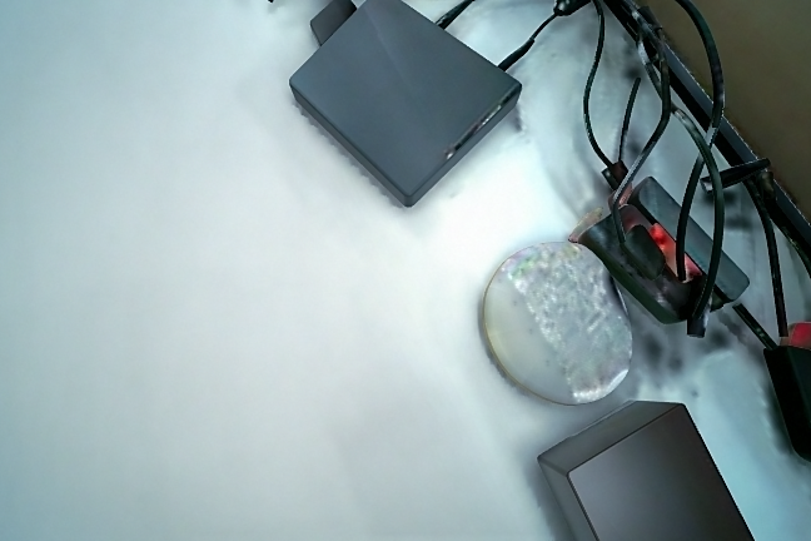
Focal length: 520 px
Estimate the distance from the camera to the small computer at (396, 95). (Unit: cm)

41.2

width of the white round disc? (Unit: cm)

9.7

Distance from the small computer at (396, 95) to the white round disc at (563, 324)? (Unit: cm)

21.3

